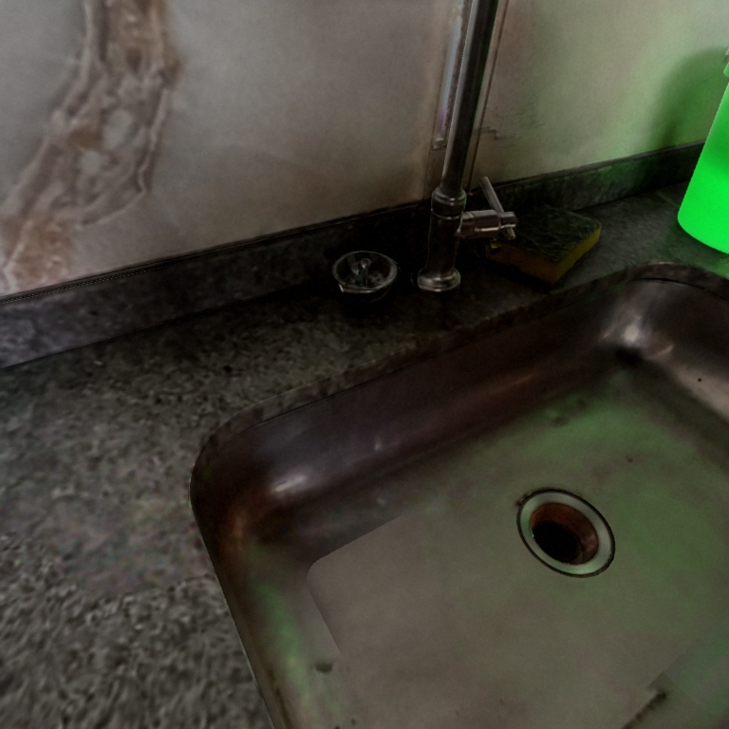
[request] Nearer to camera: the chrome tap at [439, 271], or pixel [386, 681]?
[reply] pixel [386, 681]
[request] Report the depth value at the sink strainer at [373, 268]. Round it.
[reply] 17 inches
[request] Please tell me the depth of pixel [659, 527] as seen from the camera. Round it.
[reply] 17 inches
